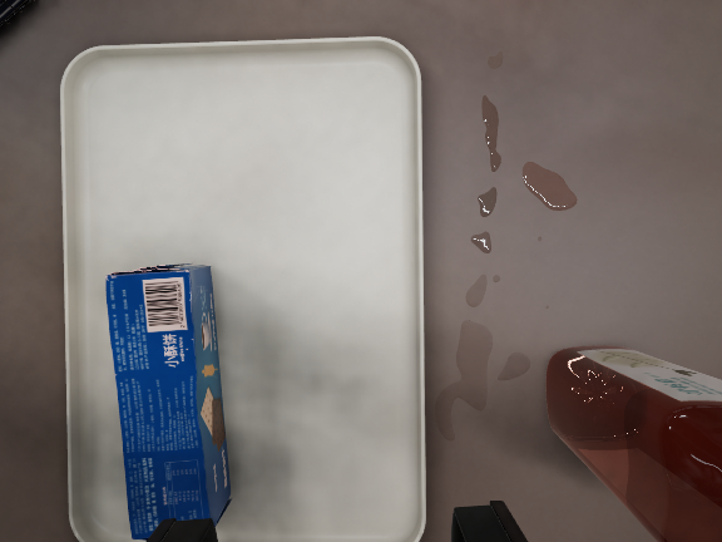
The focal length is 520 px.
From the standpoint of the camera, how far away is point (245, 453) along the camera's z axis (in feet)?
1.28

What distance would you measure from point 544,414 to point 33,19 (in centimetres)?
48.8

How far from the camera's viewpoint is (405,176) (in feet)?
1.25

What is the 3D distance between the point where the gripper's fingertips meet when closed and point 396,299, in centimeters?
23.1

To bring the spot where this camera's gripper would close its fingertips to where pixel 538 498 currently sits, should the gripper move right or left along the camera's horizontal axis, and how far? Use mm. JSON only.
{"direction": "right", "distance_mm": 138}

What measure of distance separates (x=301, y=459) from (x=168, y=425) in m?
0.10

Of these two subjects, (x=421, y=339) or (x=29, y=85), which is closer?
(x=421, y=339)

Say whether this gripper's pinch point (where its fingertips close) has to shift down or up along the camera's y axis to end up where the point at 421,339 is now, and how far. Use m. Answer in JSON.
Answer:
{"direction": "up", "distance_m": 0.031}

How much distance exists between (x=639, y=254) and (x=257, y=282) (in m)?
0.28

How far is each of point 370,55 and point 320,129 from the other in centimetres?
6.5

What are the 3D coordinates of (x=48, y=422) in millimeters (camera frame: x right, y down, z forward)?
(-241, 116, 402)

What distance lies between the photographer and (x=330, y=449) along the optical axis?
15.25 inches

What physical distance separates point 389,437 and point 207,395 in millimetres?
135

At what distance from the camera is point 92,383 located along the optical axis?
396 mm

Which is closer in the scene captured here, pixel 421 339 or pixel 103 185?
pixel 421 339

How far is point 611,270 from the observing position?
0.38 m

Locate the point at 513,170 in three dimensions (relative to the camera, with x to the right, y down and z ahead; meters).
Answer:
(0.112, -0.074, 0.381)

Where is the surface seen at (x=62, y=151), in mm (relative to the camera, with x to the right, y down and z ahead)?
(-217, -87, 379)

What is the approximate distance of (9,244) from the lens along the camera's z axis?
402 millimetres

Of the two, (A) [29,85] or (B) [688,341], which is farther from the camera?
(A) [29,85]

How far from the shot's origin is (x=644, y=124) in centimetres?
37.6

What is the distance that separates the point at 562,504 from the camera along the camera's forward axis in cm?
38.2

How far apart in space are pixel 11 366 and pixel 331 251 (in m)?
0.26

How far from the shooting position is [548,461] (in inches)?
15.03

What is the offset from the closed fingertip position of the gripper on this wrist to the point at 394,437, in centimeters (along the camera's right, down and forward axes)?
(3.2, 4.3, 22.2)
